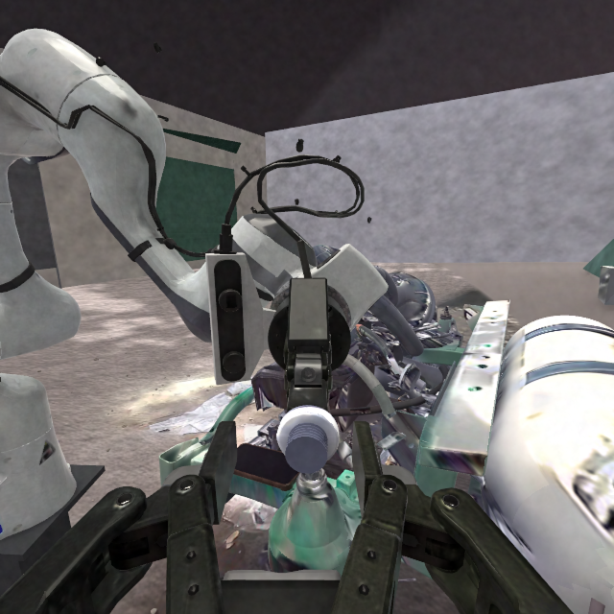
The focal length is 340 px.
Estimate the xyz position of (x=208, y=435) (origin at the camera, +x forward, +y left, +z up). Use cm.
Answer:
(73.5, 21.3, -27.7)

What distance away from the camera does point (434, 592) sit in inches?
32.00

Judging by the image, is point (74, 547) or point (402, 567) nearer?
point (74, 547)

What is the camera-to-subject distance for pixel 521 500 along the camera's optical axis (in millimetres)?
379

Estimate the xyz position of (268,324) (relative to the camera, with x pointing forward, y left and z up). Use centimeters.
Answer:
(34.7, 4.0, -1.8)

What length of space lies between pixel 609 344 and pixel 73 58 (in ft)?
2.961

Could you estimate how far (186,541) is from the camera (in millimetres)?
89

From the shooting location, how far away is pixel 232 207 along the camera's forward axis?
0.317m

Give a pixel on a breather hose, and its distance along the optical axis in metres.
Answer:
(351, 412), 0.634 metres

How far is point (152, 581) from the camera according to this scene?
0.843m

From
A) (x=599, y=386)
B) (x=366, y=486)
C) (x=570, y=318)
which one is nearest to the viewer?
(x=366, y=486)

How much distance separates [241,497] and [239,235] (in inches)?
38.05

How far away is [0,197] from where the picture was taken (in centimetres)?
48.8

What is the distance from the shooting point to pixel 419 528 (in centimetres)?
10.6

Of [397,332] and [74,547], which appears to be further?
[397,332]

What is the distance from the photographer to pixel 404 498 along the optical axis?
0.354ft

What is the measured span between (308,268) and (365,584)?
0.269m

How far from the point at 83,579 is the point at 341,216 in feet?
1.441
